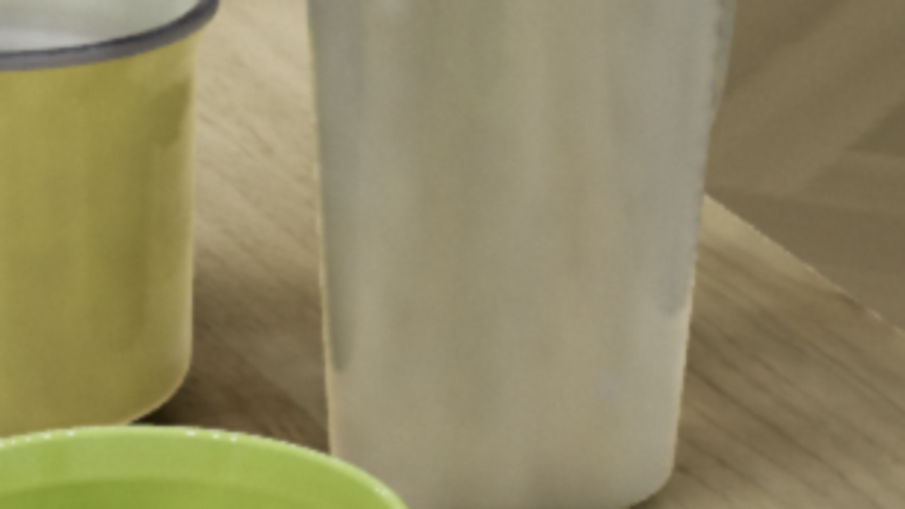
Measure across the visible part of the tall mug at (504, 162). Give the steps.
Real span ≈ 7.6 cm
Edges: (314, 169), (706, 155)
Apparent span = sqrt((706 - 314)^2 + (169 - 155)^2) = 392 px
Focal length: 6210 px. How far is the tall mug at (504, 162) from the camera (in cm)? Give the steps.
Depth = focal length * real span / apparent span = 6210 * 7.6 / 392 = 120.4 cm
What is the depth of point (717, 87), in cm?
127.1
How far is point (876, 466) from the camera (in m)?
1.248
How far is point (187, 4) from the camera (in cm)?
127.3
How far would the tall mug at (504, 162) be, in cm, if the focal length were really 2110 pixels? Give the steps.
Depth = focal length * real span / apparent span = 2110 * 7.6 / 392 = 40.9 cm
